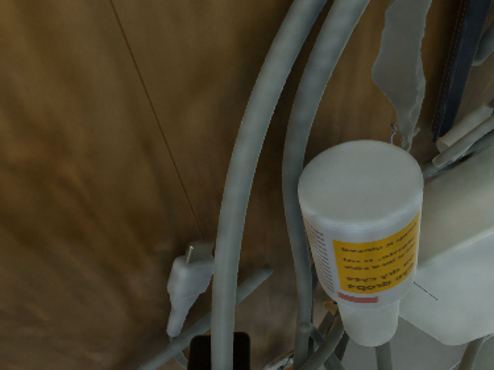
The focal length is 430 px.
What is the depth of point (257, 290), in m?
0.148
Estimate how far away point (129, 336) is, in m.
0.119
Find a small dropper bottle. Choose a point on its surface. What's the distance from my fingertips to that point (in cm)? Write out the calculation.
Where the fingertips would meet: at (223, 356), depth ≈ 11.1 cm
Small dropper bottle: at (341, 182), depth ≈ 8.9 cm
Forward = object depth − fingertip depth = 8.9 − 11.1 = -2.2 cm
Right of the fingertips ≈ 2.6 cm
Down from the fingertips ≈ -4.3 cm
Total distance = √(forward² + right² + down²) = √((-2.2)² + 2.6² + (-4.3)²) = 5.5 cm
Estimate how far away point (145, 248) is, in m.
0.095
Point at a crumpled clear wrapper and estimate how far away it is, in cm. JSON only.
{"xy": [402, 8], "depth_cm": 8.1}
